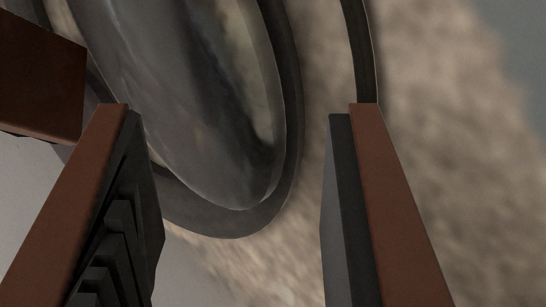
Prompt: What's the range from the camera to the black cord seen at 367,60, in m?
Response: 0.095 metres

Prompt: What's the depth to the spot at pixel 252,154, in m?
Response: 0.105 metres

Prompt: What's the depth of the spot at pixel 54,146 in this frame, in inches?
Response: 8.0 inches

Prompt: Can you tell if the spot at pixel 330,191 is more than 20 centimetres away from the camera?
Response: no

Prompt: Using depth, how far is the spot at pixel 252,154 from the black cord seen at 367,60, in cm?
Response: 2.7 centimetres

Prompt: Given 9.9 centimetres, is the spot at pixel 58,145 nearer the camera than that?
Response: no

